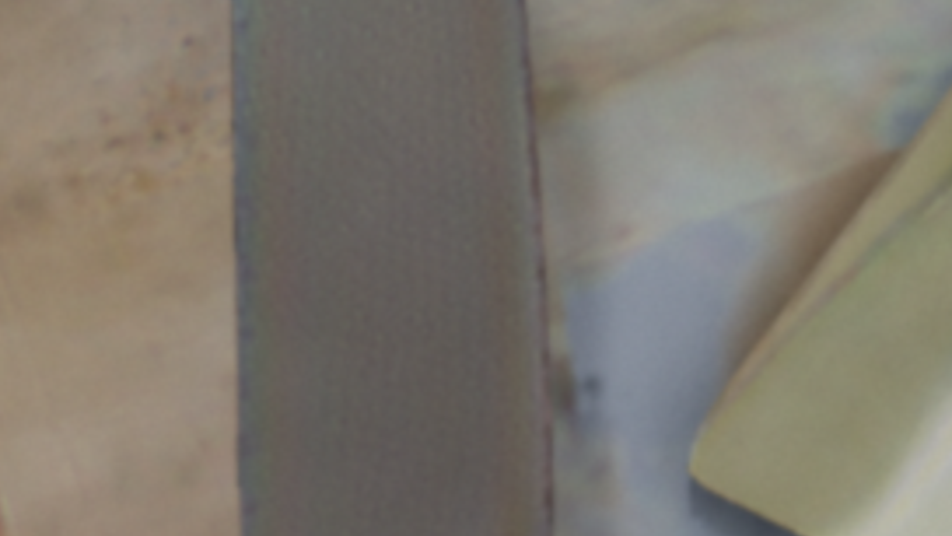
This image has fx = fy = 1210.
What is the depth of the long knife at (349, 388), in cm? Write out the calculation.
Physical span ≈ 2.9 cm
Edges: (235, 389), (552, 387)
Span in the image = √((552 − 235)² + (389 − 387)²) = 317 px
Depth = focal length × physical span / span in the image = 1210 × 2.9 / 317 = 11.1 cm
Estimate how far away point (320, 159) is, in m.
0.108
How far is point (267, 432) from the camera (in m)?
0.109
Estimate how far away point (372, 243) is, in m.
0.109
